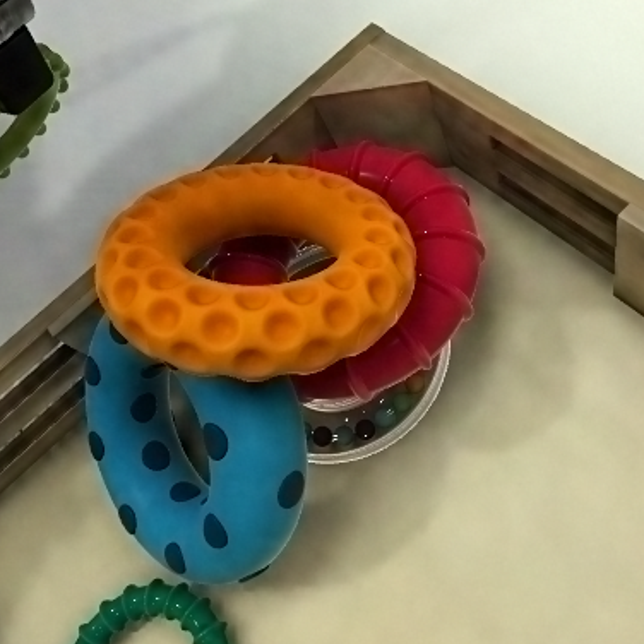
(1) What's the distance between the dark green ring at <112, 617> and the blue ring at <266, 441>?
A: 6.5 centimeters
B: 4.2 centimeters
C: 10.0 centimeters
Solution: C
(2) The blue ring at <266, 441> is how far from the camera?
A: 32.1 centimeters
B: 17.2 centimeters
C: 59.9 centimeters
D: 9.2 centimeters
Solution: B
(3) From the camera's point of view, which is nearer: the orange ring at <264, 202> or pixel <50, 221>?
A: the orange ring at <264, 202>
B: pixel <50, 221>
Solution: A
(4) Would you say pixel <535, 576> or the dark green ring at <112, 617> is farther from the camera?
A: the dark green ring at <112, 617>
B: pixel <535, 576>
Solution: A
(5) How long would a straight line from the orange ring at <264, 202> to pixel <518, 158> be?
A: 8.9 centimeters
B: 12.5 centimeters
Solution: A
